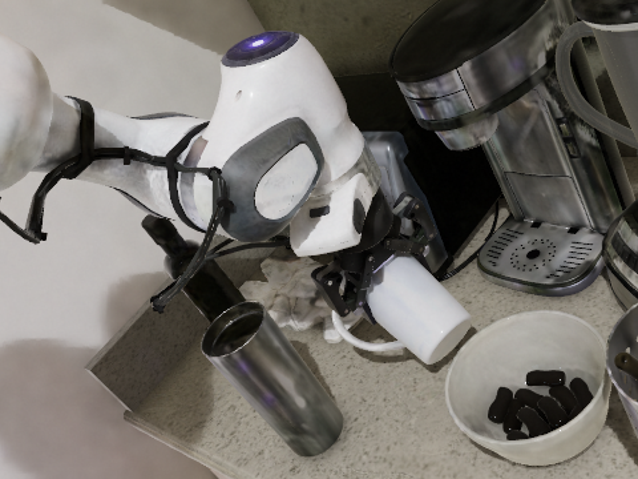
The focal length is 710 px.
- nearer to lens (the steel tumbler at x=306, y=413 / pixel x=43, y=75): Pixel x=43, y=75
- the white mug at x=400, y=306 depth estimate: 756 mm
- pixel x=320, y=322 camera depth: 1007 mm
- Distance (pixel x=31, y=189, the white mug at x=400, y=306): 544 mm
- depth reading for the bowl at x=565, y=333: 691 mm
